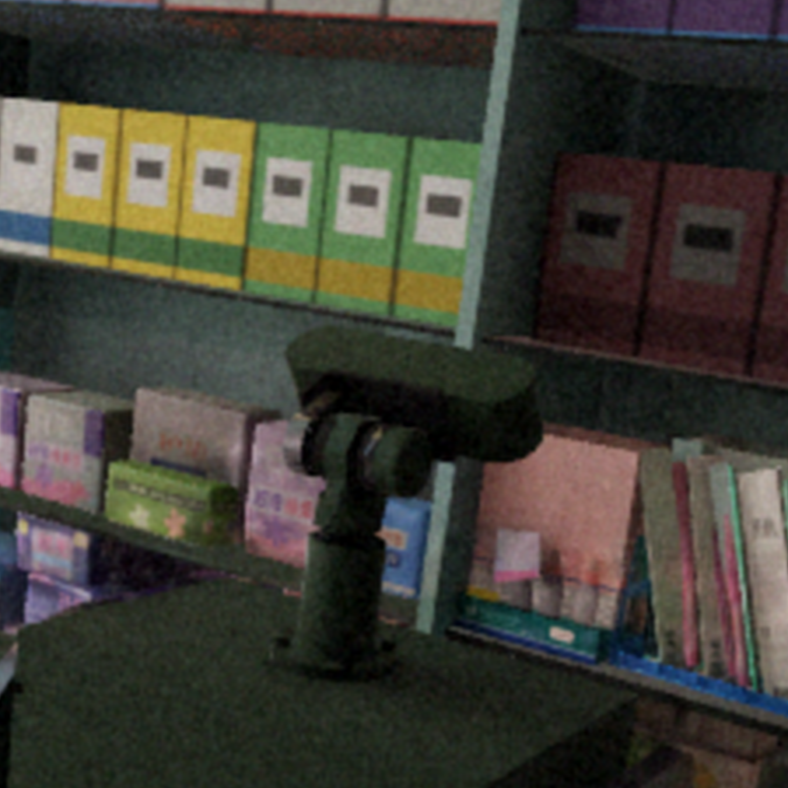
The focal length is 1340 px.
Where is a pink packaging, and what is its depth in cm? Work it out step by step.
Pixel: (586, 506)
Edge pixels: (535, 612), (583, 427)
Size in pixels = √((583 - 535)² + (612 - 427)²) = 191 px
Physical size ≈ 19.0 cm
Depth = focal length × physical size / size in pixels = 1340 × 19.0 / 191 = 133.3 cm
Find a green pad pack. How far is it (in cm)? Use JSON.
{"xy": [162, 499], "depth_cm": 156.7}
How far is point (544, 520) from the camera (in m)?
1.32
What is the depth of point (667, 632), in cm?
129.5
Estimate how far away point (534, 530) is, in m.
1.32
